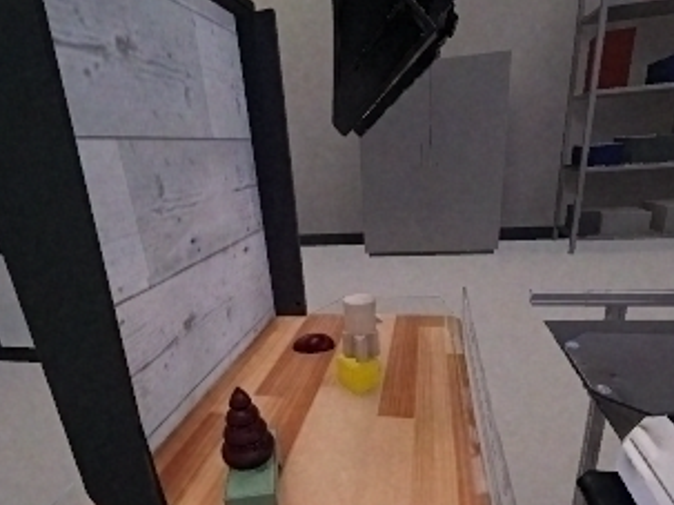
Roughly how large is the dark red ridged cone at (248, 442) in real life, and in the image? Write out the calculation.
Real size ≈ 4.0 cm
Opposite edges: (245, 471), (253, 403)
Apparent size = √((253 − 245)² + (471 − 403)²) = 68 px
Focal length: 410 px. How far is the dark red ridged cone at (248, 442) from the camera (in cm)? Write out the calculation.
Distance = focal length × real size / apparent size = 410 × 4.0 / 68 = 24.1 cm
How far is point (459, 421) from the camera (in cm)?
33.0
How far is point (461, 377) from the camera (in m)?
0.392
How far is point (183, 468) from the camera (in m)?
0.304
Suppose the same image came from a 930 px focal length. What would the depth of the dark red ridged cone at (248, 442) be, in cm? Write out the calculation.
Distance = focal length × real size / apparent size = 930 × 4.0 / 68 = 54.7 cm
